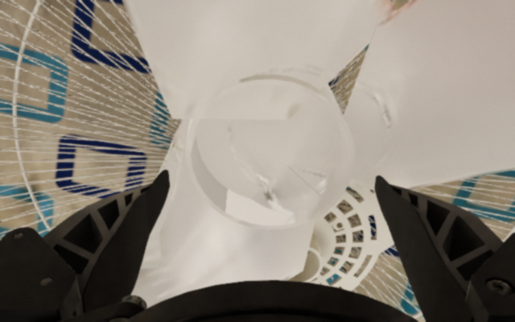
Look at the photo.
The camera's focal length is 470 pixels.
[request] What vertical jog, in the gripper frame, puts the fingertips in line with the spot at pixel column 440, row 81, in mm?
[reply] 32mm up.
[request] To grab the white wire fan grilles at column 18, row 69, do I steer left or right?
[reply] Left.
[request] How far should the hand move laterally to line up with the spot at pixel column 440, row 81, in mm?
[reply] 69mm to the right.
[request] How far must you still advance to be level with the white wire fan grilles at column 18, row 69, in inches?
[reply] 4.1in.
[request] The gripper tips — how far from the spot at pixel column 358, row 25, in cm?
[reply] 6.7cm.
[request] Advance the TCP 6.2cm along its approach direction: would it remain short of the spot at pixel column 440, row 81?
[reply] No.
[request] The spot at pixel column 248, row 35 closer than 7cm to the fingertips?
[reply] Yes.
